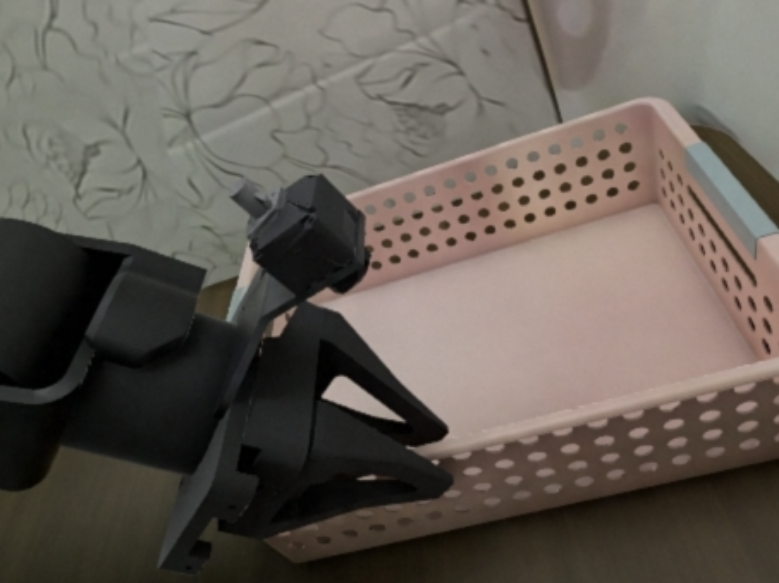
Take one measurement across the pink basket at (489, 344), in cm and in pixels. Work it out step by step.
Real span ≈ 21.8 cm
Edge pixels: (495, 146), (574, 503)
Span in pixels = √((574 − 495)² + (503 − 146)²) = 366 px
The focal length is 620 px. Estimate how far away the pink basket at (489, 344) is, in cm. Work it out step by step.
Distance from the camera = focal length × real span ÷ span in pixels = 620 × 21.8 ÷ 366 = 36.9 cm
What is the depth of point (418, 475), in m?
0.240
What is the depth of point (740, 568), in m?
0.258
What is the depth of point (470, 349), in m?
0.393
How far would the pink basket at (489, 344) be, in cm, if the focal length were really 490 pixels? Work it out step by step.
Distance from the camera = focal length × real span ÷ span in pixels = 490 × 21.8 ÷ 366 = 29.2 cm
